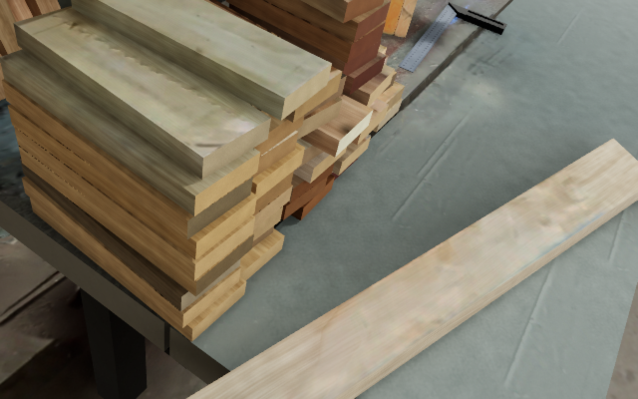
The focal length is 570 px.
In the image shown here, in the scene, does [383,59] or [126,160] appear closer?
[126,160]

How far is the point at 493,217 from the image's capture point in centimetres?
74.7

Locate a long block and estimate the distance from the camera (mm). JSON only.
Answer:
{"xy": [289, 142], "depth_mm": 568}

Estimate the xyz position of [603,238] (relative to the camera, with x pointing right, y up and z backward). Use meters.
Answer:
(0.404, -0.056, -0.806)

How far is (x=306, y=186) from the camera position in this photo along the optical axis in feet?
2.229

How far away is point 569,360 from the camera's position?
2.114 feet

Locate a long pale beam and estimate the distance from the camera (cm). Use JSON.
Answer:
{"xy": [367, 321], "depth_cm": 59.1}

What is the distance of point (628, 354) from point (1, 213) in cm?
172.0

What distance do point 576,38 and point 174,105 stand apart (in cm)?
110.1

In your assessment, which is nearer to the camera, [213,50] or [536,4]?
[213,50]

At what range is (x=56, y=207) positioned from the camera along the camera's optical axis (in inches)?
23.66

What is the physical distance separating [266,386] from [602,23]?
1276 millimetres

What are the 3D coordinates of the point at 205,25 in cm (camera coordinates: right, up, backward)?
(-10.8, 16.6, -54.4)

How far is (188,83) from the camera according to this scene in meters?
0.514

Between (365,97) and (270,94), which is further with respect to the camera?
(365,97)

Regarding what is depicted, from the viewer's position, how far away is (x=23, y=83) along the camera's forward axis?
1.724ft

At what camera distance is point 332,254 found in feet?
2.263

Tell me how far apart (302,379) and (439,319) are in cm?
16.8

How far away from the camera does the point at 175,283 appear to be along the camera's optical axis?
531mm
